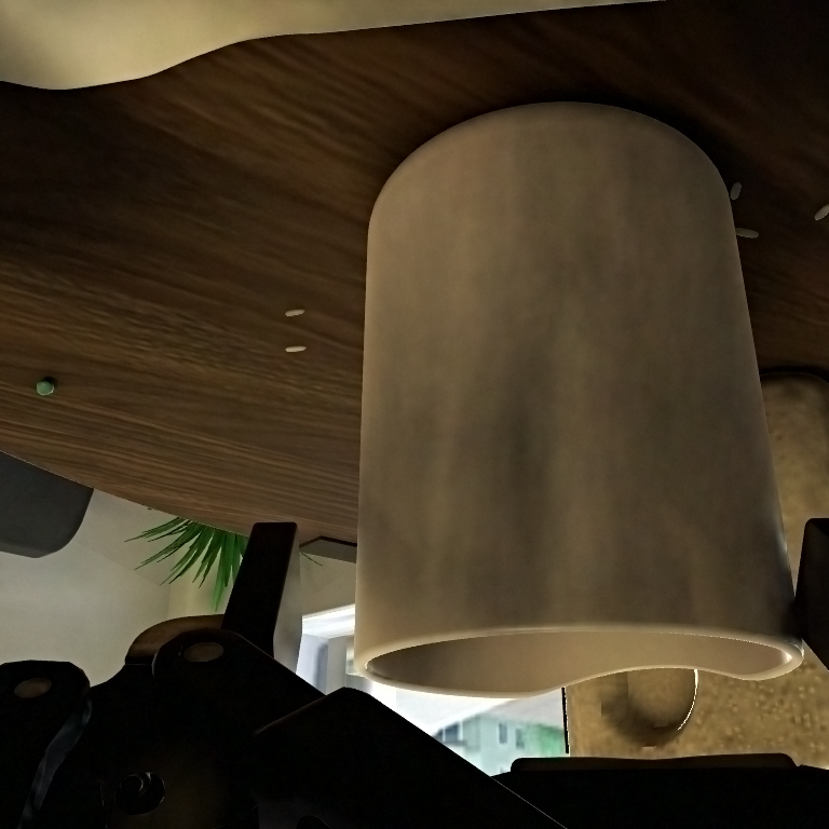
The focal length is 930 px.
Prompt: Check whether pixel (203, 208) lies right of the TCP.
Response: no

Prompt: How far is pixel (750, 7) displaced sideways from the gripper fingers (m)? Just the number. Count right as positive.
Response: 0.036

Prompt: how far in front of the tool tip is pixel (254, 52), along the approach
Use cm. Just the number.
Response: 2.8

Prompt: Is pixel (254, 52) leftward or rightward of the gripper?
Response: left

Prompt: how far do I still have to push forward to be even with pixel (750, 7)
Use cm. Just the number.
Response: 1.7

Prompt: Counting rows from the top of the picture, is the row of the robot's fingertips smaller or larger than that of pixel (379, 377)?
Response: larger

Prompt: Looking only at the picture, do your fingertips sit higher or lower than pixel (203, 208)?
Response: lower

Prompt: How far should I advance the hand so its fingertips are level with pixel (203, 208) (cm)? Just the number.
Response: 6.4

